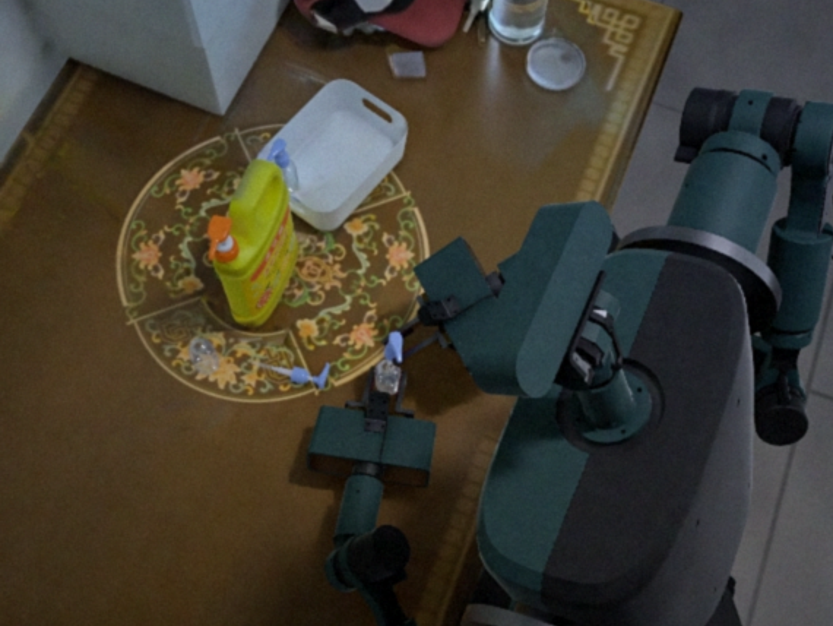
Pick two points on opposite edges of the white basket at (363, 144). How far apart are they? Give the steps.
True size ~ 15.3 cm
Edges: (295, 115), (374, 188)
Size in the image = sqrt((374 - 295)**2 + (188 - 115)**2) = 108 px
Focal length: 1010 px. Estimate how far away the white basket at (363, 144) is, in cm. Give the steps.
Depth = focal length * true size / size in the image = 1010 * 15.3 / 108 = 143.1 cm
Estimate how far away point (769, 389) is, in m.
1.180
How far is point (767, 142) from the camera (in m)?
1.018
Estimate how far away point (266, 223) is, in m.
1.257
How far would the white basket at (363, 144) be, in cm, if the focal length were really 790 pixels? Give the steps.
Depth = focal length * true size / size in the image = 790 * 15.3 / 108 = 111.9 cm
